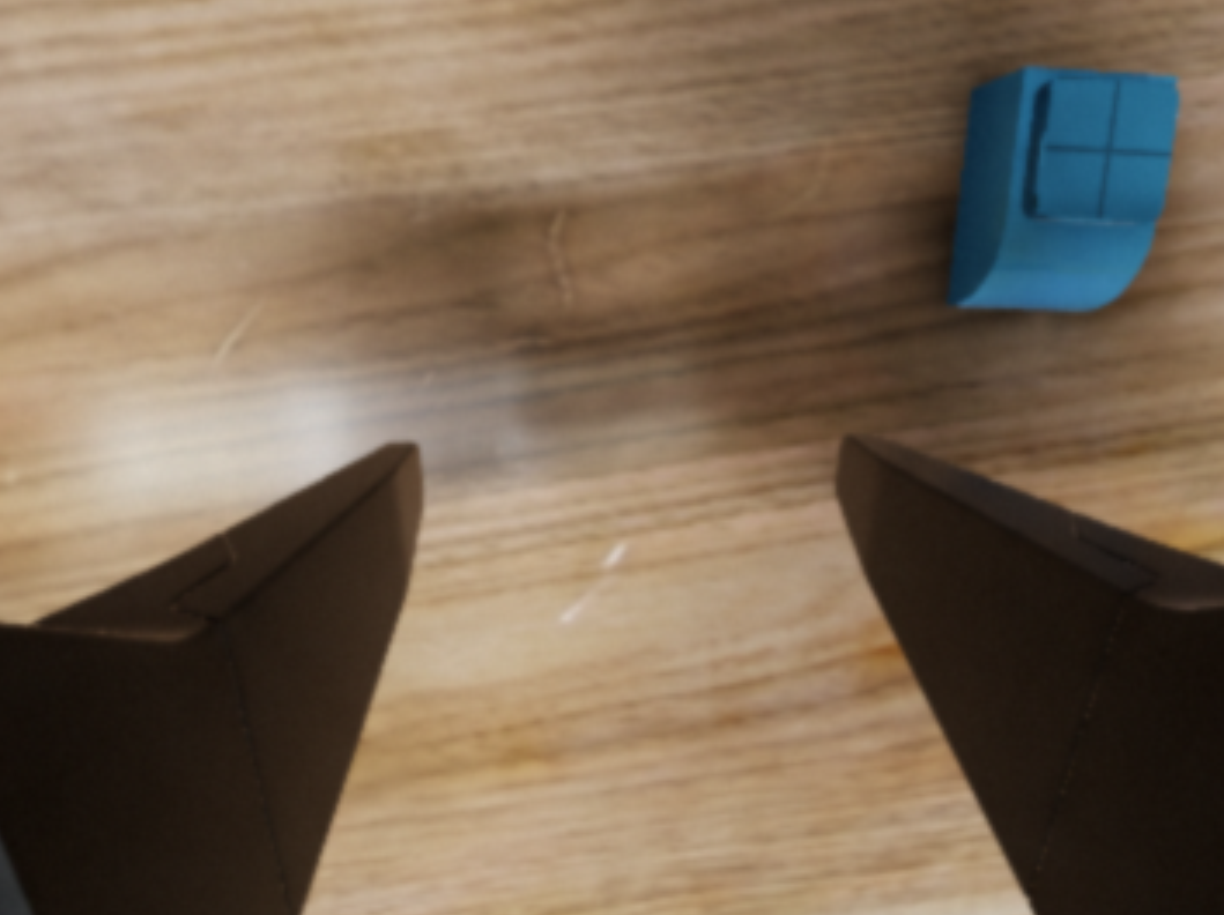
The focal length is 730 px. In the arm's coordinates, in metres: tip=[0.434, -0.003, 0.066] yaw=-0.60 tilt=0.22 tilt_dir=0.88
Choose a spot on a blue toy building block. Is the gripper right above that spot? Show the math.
Blue toy building block: pixel (1069, 192)
Going straight down, the gripper lands at: (607, 401)
Offset right in the image ≈ 0.089 m
Offset up in the image ≈ 0.044 m
Image right, in the arm's axes = (cos(yaw), sin(yaw)) = (cos(-0.60), sin(-0.60)) = (0.825, -0.565)
Image up, in the arm's axes = (-sin(yaw), cos(yaw)) = (0.565, 0.825)
Move = offset right * image right + offset up * image up = 0.089 * (0.825, -0.565) + 0.044 * (0.565, 0.825) = (0.098, -0.014) m
Goal = tip + move = (0.434, -0.003) + (0.098, -0.014) = (0.532, -0.017) m
Distance to move = sqrt(0.098^2 + (-0.014)^2) = 0.099 m
Lined up (within 0.02 m)? 0.099 >= 0.02, so no
